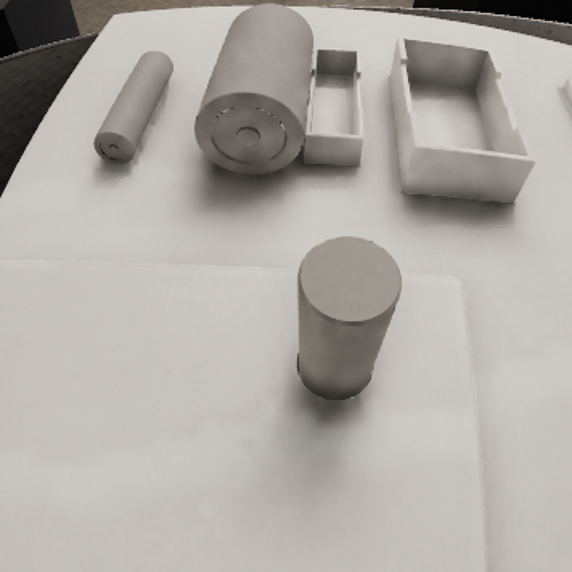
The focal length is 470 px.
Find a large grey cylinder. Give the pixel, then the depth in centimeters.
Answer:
[272, 52], 13.2 centimeters

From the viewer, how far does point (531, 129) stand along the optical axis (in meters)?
0.162

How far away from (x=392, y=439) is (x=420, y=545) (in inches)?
0.91

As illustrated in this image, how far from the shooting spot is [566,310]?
12.1 centimetres

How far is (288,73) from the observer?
0.131 metres

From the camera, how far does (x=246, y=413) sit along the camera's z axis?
3.81 inches

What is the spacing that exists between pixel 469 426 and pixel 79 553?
0.088 meters

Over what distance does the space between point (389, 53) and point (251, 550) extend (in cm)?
19.3

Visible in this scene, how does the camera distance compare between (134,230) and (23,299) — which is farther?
(134,230)

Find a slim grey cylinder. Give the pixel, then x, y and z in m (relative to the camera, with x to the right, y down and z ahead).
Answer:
(126, 111), at (-0.055, -0.059, 0.147)

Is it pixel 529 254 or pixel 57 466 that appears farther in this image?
pixel 529 254

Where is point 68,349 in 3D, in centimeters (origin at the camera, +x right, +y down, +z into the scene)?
(-5.3, 1.5, 10.5)

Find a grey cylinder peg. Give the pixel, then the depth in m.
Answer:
(349, 296), 0.069 m

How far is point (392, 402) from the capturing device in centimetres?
9.7

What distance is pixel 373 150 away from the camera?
154mm

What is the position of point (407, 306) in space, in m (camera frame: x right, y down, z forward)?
(0.029, 0.005, 0.108)

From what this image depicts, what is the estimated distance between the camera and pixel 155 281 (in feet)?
0.373

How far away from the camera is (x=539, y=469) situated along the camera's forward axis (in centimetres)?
9.9

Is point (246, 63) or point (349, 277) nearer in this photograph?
point (349, 277)
